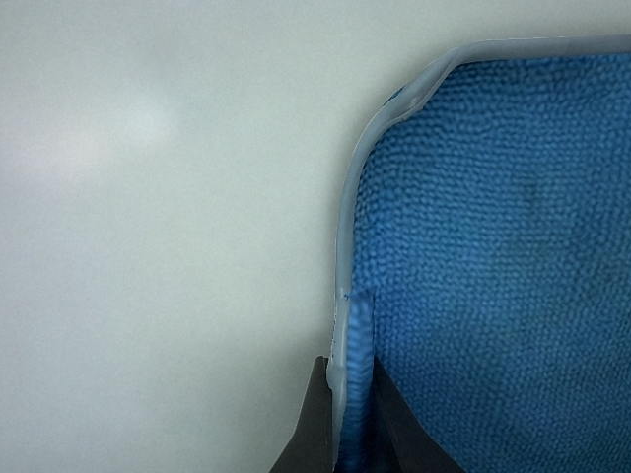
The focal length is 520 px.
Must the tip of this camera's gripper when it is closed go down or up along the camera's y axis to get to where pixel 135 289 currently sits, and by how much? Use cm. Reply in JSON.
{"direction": "up", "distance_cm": 2.0}

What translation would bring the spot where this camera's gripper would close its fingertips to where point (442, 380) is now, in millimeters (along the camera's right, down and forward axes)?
(23, 1, 4)

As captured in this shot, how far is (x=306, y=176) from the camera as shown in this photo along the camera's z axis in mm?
123

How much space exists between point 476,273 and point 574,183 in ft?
0.09

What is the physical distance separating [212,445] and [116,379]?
32mm

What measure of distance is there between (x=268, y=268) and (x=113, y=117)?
0.05m

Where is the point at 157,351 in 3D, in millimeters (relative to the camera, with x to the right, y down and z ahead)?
(-41, 30, 134)

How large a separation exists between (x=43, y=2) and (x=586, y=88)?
0.381 ft

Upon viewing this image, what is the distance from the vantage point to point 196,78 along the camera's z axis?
0.379ft

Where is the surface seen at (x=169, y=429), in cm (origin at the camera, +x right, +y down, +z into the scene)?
(-4.0, 5.3, 14.1)

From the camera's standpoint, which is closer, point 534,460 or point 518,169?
point 518,169

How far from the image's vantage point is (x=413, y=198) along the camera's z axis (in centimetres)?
11.1

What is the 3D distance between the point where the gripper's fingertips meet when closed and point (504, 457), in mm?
47

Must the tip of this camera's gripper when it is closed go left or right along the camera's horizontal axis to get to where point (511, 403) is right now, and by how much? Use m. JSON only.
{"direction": "right", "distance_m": 0.039}

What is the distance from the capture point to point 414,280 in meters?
0.12

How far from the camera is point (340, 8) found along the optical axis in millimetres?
113

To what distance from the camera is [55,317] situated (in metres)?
0.13

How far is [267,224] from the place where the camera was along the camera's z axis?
4.95 inches

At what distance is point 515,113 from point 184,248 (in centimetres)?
8.1

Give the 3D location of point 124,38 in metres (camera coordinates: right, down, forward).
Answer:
(-0.042, -0.043, 0.112)

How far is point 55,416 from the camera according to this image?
0.14 m

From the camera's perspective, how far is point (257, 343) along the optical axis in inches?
5.31

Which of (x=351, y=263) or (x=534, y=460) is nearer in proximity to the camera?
(x=351, y=263)

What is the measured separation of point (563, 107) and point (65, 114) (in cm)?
10.9

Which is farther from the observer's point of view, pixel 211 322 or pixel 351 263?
pixel 211 322
